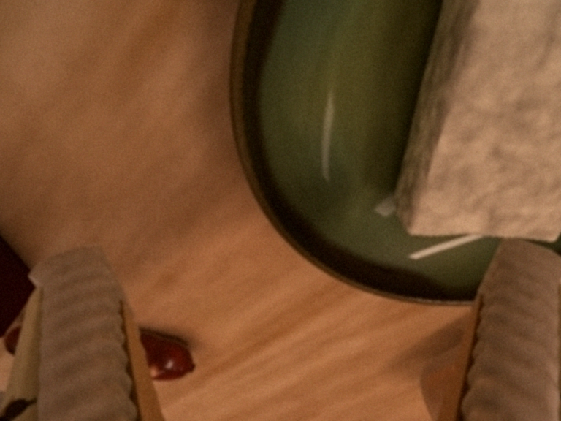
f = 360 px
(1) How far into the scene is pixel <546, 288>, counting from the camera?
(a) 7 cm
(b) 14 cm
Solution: a
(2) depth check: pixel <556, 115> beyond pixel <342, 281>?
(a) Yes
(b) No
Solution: b
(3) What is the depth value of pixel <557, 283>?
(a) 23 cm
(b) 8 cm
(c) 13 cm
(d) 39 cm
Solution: b
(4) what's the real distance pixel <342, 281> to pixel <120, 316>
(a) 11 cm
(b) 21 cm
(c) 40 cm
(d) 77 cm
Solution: a
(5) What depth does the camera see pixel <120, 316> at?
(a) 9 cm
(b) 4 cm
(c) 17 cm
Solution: a
